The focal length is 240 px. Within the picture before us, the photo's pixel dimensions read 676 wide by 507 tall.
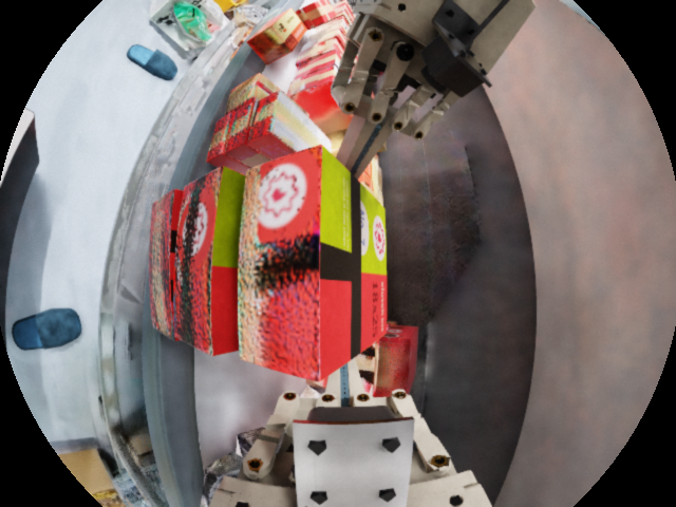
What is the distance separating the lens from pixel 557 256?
0.338 m

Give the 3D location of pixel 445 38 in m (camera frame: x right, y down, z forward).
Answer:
(0.047, -0.094, 0.066)

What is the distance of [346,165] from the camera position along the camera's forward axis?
0.157 meters

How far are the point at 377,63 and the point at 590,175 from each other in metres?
0.355

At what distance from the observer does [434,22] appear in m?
0.069

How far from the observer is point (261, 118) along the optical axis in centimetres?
20.1

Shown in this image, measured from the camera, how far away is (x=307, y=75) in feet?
1.150

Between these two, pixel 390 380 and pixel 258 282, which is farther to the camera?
pixel 390 380

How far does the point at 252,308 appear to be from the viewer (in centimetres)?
12.1

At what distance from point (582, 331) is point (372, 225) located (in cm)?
39.6

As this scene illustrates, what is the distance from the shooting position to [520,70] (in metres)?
0.306

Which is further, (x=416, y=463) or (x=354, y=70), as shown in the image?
(x=354, y=70)

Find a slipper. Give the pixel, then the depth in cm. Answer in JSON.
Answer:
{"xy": [77, 324], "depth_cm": 34.7}

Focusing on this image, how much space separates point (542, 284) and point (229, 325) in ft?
2.045

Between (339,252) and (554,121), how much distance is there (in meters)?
0.477

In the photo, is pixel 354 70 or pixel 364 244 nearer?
pixel 354 70

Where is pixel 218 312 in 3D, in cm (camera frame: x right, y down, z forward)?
(-7.0, 3.4, 12.5)

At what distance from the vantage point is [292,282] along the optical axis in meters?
0.111

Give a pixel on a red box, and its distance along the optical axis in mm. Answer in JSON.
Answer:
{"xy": [165, 264], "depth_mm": 148}
